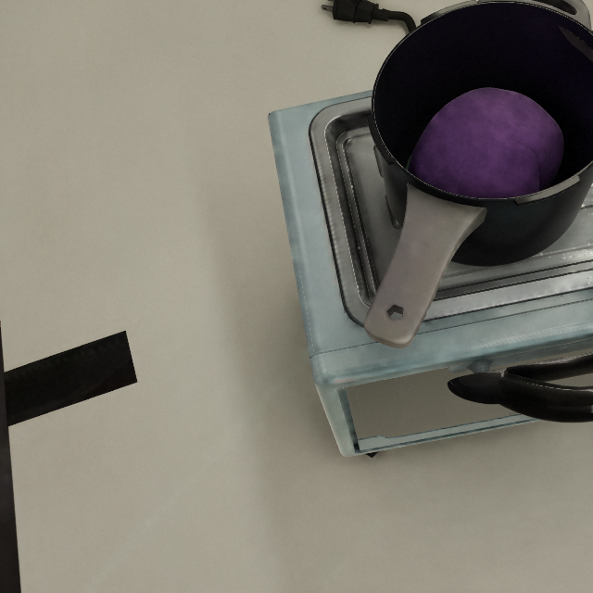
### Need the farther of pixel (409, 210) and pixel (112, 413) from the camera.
pixel (112, 413)

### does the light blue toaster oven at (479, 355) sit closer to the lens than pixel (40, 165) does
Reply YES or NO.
YES

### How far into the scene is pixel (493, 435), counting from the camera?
56.0 centimeters

